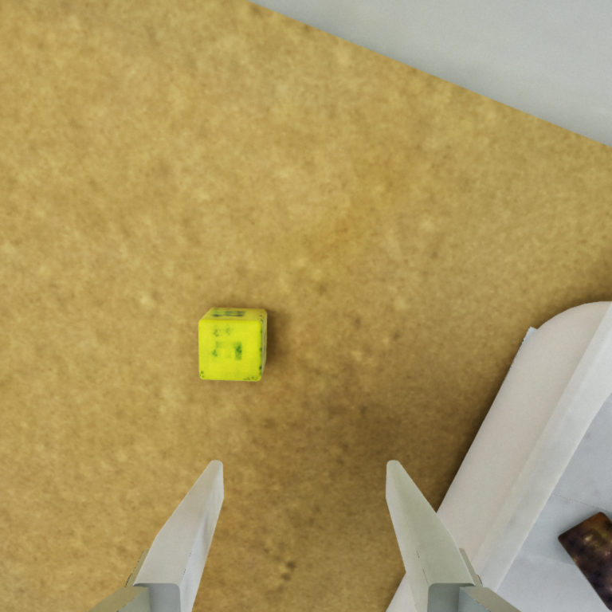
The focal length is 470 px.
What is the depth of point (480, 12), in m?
0.188
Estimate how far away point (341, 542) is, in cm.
33.6
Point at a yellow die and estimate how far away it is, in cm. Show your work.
Location: (241, 353)
Edge pixels: (198, 342), (266, 345)
Size in pixels = sqrt((266 - 198)**2 + (345 - 342)**2) = 68 px
Actual size ~ 4.1 cm
Depth = focal length * actual size / size in pixels = 470 * 4.1 / 68 = 28.3 cm
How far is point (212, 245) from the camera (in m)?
0.292
